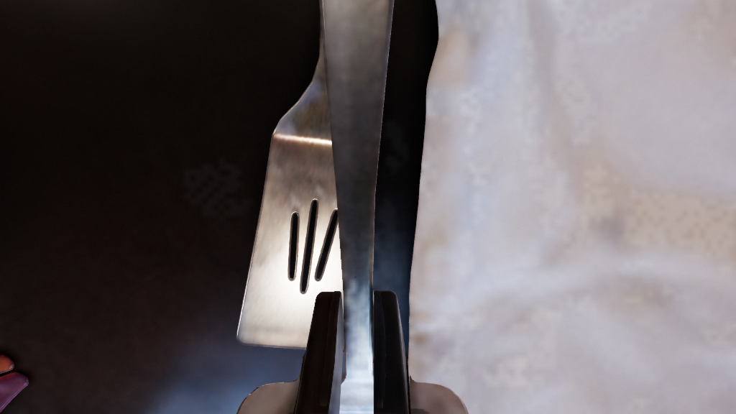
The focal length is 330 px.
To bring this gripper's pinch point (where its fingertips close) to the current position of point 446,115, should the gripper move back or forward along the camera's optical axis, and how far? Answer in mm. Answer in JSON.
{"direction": "forward", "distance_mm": 34}

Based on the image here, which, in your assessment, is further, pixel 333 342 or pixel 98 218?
pixel 98 218

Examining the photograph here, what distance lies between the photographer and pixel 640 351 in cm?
17.9

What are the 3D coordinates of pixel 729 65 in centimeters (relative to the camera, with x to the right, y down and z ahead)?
(15.5, -6.1, 14.4)

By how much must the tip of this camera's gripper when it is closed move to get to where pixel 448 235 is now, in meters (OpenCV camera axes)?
(0.041, -0.018, 0.058)

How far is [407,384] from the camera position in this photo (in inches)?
2.82

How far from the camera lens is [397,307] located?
0.089 metres

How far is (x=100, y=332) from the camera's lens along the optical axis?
0.210m

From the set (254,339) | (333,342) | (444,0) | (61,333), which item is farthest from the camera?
(61,333)

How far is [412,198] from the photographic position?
17.9 cm

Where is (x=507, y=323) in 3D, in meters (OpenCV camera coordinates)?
(0.074, 0.062, 0.178)

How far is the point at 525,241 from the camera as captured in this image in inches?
5.99

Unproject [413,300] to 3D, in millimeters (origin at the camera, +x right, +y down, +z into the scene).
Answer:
(26, 52, 188)

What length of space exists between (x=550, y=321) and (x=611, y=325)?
0.030 metres

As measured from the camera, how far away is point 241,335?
147 mm

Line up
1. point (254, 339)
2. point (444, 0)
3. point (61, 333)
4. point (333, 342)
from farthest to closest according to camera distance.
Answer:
point (61, 333) → point (254, 339) → point (444, 0) → point (333, 342)

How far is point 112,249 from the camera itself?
189 mm

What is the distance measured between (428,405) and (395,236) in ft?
0.401

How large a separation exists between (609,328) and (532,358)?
4.1cm

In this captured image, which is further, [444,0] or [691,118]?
[691,118]

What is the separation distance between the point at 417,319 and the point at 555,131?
119 millimetres

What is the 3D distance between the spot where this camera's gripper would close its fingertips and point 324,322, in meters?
0.018

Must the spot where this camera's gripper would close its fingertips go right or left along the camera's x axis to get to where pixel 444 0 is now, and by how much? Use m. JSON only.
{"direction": "right", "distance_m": 0.031}

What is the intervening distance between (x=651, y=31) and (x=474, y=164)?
94mm

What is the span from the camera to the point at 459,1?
0.117 m

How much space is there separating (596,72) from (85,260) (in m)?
0.279
